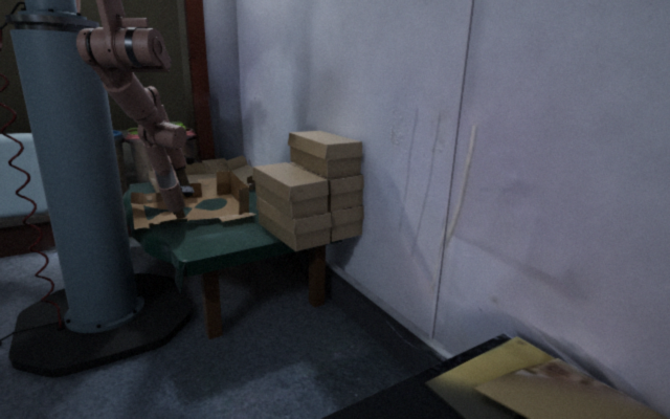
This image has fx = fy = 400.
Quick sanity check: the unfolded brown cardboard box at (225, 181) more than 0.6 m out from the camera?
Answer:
Yes
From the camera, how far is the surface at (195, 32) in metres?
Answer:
1.69 m
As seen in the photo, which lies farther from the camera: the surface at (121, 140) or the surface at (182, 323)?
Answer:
The surface at (121, 140)
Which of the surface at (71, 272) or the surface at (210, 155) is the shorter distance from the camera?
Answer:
The surface at (71, 272)
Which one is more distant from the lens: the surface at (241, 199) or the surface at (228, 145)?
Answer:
The surface at (228, 145)
